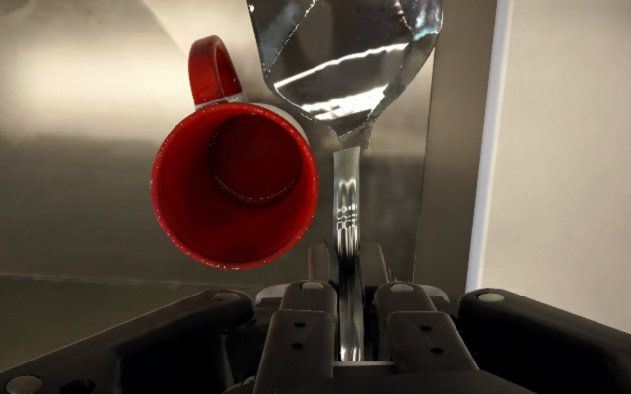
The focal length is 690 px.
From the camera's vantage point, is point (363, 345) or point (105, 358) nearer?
point (105, 358)

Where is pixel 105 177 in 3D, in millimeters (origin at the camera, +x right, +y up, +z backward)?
(-145, 13, -474)

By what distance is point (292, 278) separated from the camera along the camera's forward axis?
0.488 meters

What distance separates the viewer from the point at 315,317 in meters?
0.128

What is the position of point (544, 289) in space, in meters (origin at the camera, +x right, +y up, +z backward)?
(0.106, -0.042, -0.317)

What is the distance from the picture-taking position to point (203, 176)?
0.448 meters

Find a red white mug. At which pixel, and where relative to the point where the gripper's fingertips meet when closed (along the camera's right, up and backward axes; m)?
[208,208], offset (-0.075, 0.017, -0.224)

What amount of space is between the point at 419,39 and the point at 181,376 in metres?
0.104

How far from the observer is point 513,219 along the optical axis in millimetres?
310

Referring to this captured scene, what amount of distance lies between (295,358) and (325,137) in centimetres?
36.5

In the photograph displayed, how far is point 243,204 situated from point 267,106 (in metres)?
0.070

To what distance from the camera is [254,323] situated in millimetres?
148

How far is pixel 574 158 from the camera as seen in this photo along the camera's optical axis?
1.001 feet

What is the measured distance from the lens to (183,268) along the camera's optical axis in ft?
1.593

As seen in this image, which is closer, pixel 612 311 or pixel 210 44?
pixel 612 311

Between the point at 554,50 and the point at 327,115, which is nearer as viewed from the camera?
the point at 327,115

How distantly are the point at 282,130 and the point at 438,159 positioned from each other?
107 mm

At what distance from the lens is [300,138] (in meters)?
0.359
